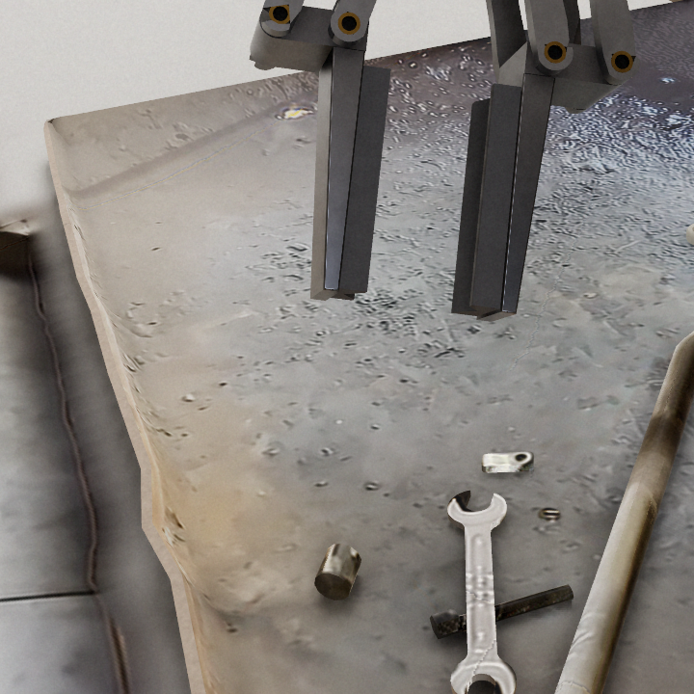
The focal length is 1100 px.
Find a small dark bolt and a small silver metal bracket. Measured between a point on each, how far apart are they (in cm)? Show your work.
Small dark bolt: pixel (502, 613), depth ≈ 39.0 cm
Small silver metal bracket: pixel (496, 459), depth ≈ 45.9 cm
Offset in the image plane ≈ 5.0 cm
Depth offset = 45.9 − 39.0 = 6.9 cm
Distance = √(offset in the image plane² + depth offset²) = √(5.0² + 6.9²) = 8.5 cm
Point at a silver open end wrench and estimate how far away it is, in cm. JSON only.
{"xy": [481, 664], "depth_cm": 36.6}
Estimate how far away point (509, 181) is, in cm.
29.7
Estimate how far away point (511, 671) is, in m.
0.360
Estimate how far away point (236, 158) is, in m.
0.780
